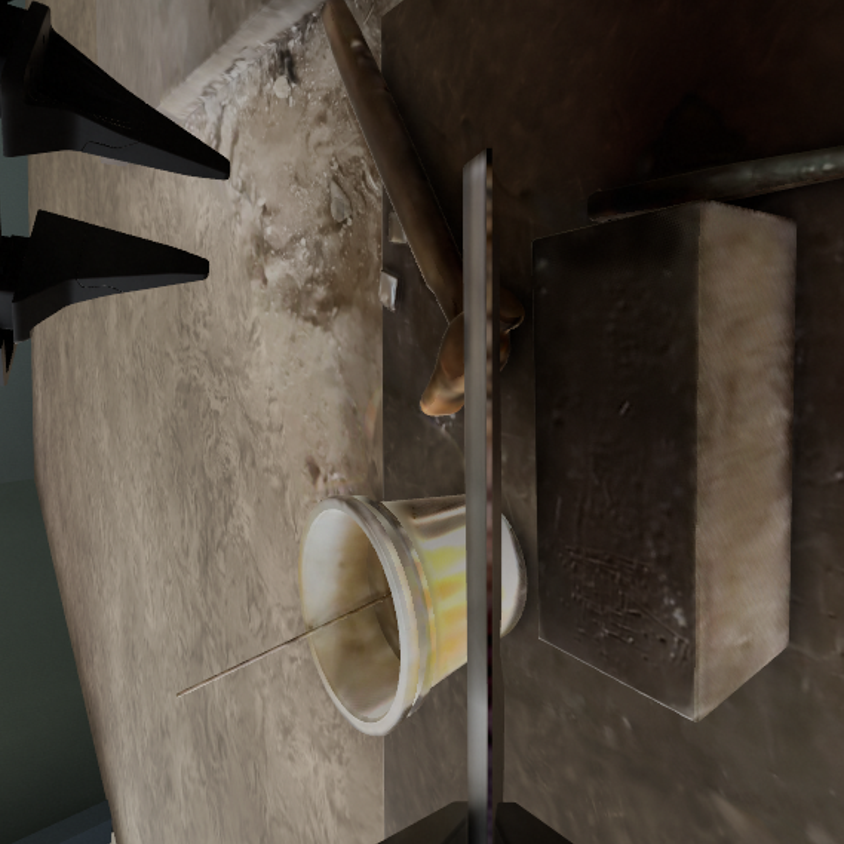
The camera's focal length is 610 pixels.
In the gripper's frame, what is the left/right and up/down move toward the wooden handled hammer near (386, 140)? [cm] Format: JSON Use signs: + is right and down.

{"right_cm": -7.2, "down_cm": -25.1}

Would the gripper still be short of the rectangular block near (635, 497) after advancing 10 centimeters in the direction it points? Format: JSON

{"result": false}

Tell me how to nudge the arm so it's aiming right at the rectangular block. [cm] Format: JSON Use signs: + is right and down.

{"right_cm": 4.4, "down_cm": -5.6}

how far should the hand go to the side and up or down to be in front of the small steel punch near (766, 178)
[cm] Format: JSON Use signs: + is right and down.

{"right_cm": 9.3, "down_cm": -16.4}

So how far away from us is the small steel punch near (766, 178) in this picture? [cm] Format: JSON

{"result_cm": 21.3}

